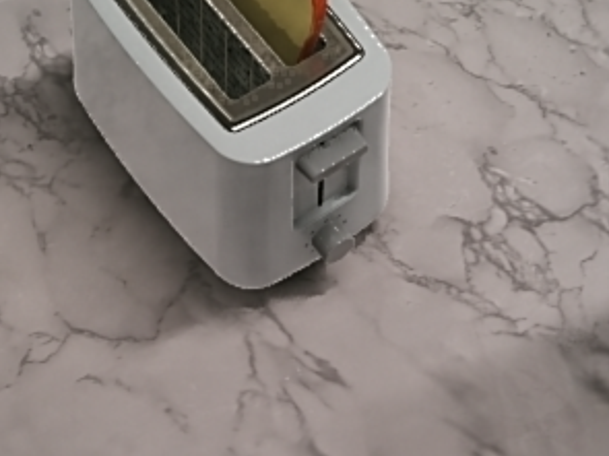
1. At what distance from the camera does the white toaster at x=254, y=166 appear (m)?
1.12m
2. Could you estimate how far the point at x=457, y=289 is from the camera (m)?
1.26m
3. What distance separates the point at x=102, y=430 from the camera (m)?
1.21m
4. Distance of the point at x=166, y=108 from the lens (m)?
1.14m
